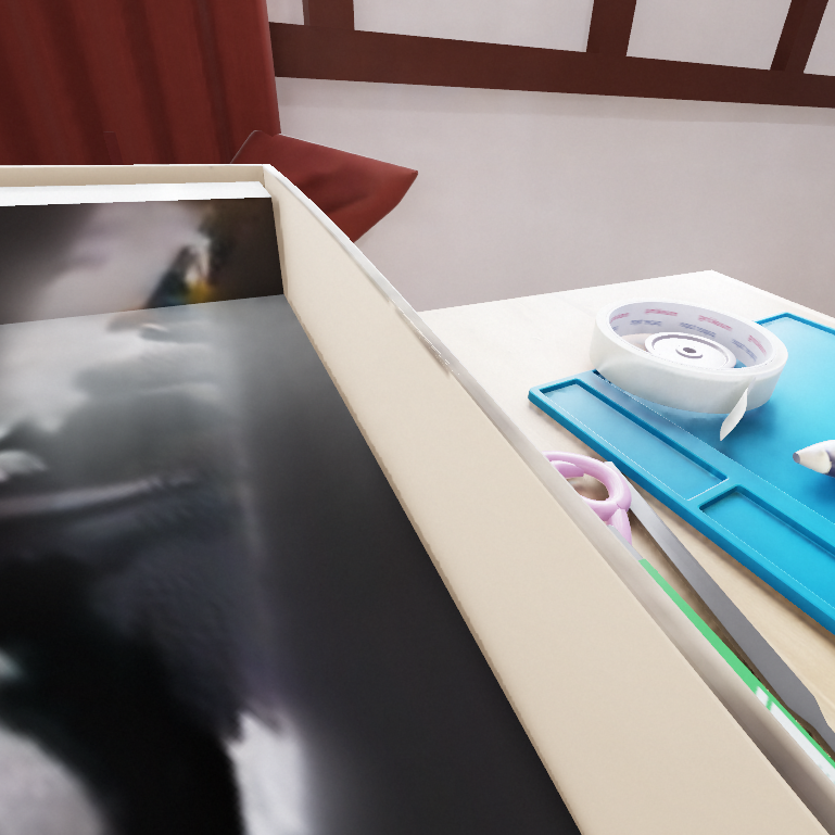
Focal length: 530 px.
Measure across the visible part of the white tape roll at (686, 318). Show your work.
True size ≈ 9.6 cm
Edge pixels: (599, 309), (769, 397)
Size in the image = sqrt((769 - 599)^2 + (397 - 309)^2) = 191 px
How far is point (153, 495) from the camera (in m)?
0.10
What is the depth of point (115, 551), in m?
0.09
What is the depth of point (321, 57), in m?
0.60
